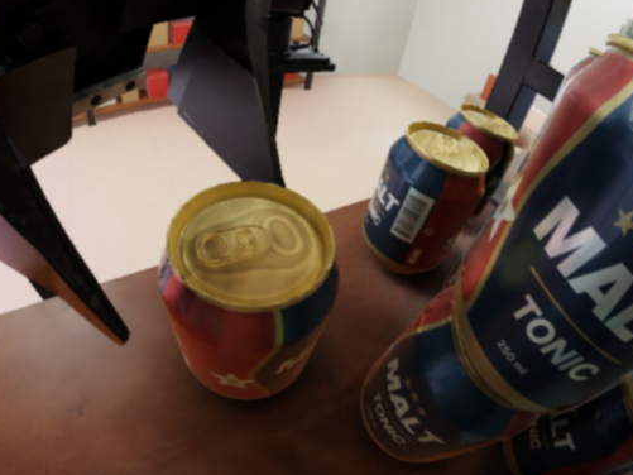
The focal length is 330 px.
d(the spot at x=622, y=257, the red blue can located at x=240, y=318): 9 cm
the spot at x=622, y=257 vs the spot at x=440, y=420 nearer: the spot at x=622, y=257
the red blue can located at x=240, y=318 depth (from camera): 9 cm
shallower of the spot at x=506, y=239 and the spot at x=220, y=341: the spot at x=506, y=239
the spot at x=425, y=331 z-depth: 10 cm
